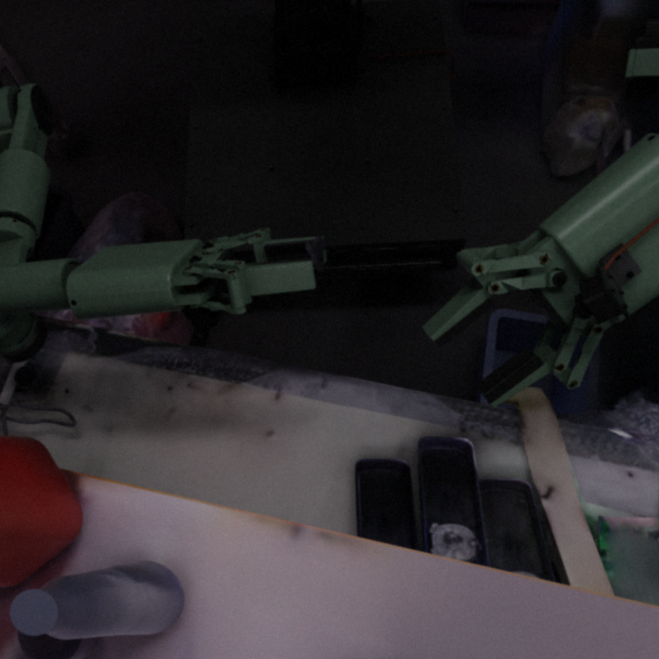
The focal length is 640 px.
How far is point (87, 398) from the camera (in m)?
0.83
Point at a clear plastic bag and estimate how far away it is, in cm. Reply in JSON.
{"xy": [613, 465], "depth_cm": 71.7}
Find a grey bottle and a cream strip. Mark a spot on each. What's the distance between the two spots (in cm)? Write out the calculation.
Grey bottle: at (143, 607), depth ≈ 23.9 cm
Cream strip: at (554, 490), depth ≈ 70.7 cm
Difference across the image ≈ 37.9 cm
Depth difference = 70.7 − 23.9 = 46.8 cm
Distance = √(difference across the image² + depth difference²) = √(37.9² + 46.8²) = 60.2 cm
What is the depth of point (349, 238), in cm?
119.8
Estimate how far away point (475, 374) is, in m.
1.45
